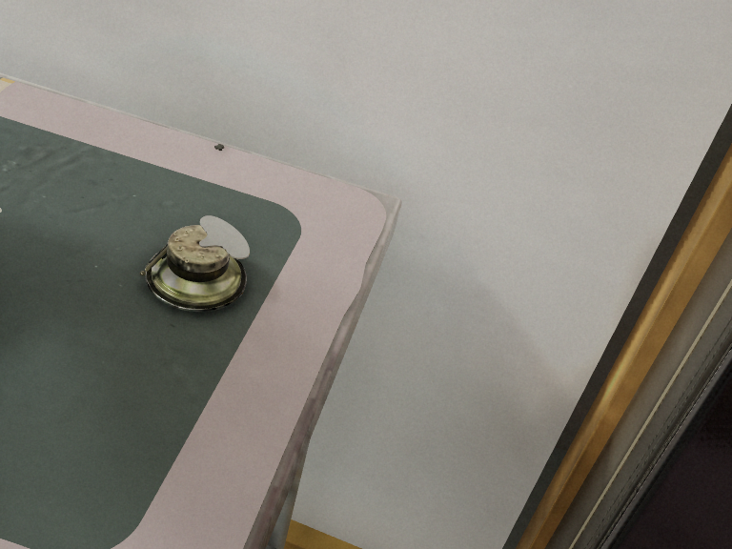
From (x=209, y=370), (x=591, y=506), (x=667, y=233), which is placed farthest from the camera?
(x=667, y=233)

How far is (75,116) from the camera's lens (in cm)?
67.2

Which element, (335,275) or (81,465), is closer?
(81,465)

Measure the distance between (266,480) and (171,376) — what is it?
8.7 centimetres

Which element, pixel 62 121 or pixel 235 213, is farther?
pixel 62 121

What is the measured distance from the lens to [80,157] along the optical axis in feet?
2.076

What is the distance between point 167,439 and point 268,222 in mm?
204

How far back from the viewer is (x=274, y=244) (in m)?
0.601

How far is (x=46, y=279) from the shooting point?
53.2 centimetres

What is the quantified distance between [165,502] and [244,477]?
4.2cm

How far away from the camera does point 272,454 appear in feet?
1.529

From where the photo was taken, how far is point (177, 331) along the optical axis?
0.521 m

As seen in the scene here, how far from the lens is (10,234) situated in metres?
0.556

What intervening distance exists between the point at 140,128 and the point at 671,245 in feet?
2.305

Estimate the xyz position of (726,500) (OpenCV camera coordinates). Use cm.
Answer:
(23.8, 15.0, 57.6)

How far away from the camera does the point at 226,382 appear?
0.498 meters

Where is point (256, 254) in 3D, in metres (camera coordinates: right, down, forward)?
(-0.074, -0.014, 0.589)

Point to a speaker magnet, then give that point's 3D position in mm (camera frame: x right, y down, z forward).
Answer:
(198,275), at (-102, 1, 532)
